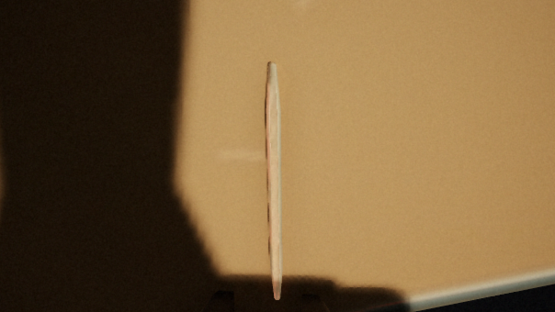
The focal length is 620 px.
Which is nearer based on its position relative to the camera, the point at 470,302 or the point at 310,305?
the point at 310,305

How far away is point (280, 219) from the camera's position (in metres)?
0.093

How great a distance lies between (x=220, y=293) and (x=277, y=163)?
0.027 meters

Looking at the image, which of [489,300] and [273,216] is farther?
[489,300]

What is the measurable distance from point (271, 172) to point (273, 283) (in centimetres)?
2.2

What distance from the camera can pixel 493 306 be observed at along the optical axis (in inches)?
12.17

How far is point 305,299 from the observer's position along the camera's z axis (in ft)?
0.324

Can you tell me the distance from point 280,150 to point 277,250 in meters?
0.018

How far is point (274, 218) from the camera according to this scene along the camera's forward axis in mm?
92

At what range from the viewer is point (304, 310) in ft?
0.311

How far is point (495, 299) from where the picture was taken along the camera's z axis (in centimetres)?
30.6

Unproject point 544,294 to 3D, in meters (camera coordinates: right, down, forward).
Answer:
(0.131, 0.068, 0.305)

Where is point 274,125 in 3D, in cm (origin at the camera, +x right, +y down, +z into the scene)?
(0.0, -0.4, 8.3)

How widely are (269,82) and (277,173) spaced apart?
14mm

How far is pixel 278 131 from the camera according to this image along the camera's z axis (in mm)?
84

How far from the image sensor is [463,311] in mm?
311
